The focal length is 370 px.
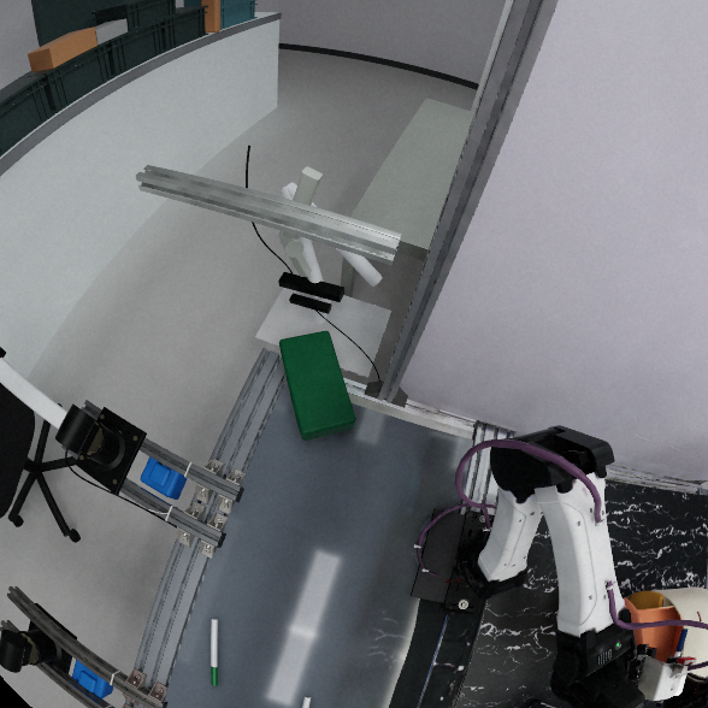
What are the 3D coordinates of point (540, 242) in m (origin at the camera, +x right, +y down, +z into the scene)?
(0.205, -0.121, 0.357)

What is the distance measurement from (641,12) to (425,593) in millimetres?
835

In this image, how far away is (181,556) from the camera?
1.913 ft

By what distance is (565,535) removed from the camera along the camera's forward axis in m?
0.30

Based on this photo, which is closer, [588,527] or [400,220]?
[588,527]

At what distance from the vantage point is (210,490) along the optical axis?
63.4 cm

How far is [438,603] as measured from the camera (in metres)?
0.57

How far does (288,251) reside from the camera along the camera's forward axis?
2.084ft

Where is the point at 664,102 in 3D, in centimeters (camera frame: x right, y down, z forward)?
(25.9, -20.8, 17.6)

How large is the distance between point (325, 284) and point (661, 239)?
1.966 feet

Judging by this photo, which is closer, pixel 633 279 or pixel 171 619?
pixel 633 279

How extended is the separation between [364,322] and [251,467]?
0.41 m

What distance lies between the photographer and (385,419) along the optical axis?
2.449 feet

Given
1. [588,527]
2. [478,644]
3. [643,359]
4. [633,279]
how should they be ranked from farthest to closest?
1. [478,644]
2. [643,359]
3. [633,279]
4. [588,527]

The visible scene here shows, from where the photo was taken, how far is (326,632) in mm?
534

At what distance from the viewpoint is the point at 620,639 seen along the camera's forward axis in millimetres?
232

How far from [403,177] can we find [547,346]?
90.6 cm

